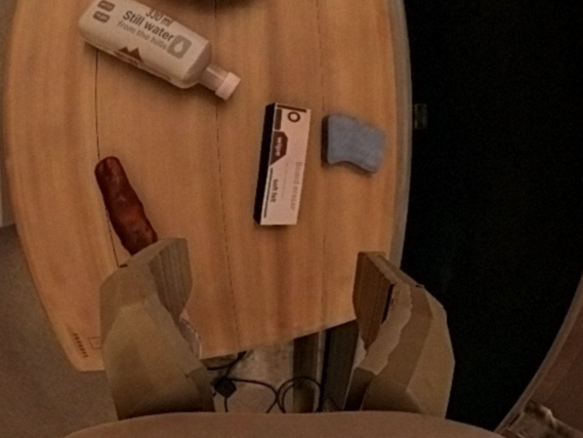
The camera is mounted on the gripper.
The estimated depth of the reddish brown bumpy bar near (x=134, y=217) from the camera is 10.8 in.
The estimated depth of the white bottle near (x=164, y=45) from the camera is 8.7 in.
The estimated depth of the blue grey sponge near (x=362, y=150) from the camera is 15.2 in.
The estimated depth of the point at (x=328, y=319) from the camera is 18.9 in.
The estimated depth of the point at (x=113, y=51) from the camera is 8.5 in.
